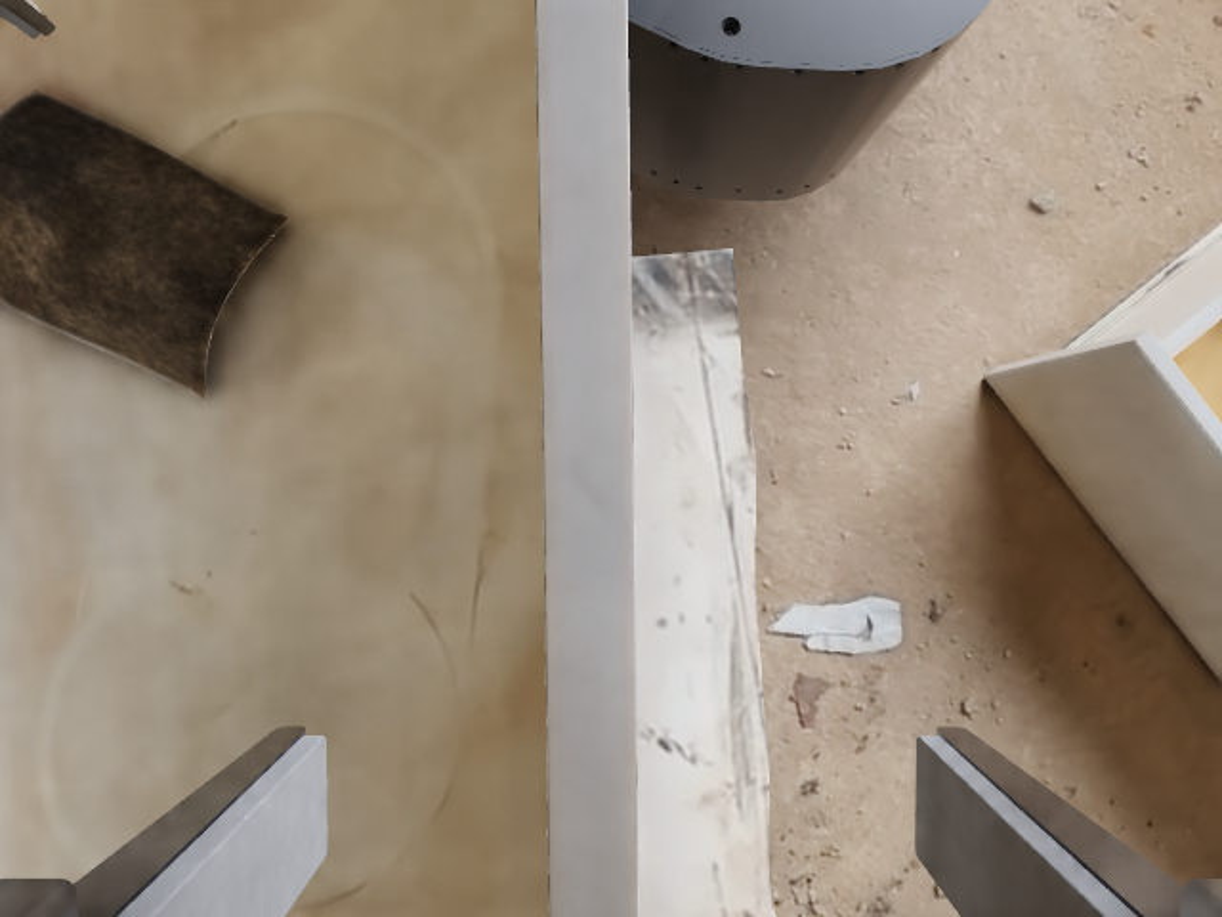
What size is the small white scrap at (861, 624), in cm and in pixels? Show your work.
Actual size ≈ 12.5 cm
Edge pixels: (794, 633), (900, 620)
Size in pixels = √((900 − 794)² + (633 − 620)²) = 107 px
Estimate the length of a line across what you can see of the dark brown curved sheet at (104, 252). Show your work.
Actual size ≈ 9.5 cm
Edge pixels: (66, 335), (154, 147)
Size in pixels = √((154 − 66)² + (335 − 147)²) = 208 px
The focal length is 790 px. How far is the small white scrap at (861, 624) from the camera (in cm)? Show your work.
Depth = focal length × actual size ÷ size in pixels = 790 × 12.5 ÷ 107 = 92.3 cm
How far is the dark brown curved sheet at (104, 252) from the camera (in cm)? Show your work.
Depth = focal length × actual size ÷ size in pixels = 790 × 9.5 ÷ 208 = 36.1 cm
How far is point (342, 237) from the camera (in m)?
0.37
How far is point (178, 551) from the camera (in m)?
0.37
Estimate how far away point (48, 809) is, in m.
0.38
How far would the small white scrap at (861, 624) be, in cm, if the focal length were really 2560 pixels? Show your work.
Depth = focal length × actual size ÷ size in pixels = 2560 × 12.5 ÷ 107 = 299.1 cm
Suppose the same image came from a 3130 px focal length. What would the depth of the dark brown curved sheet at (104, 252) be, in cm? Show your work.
Depth = focal length × actual size ÷ size in pixels = 3130 × 9.5 ÷ 208 = 143.0 cm
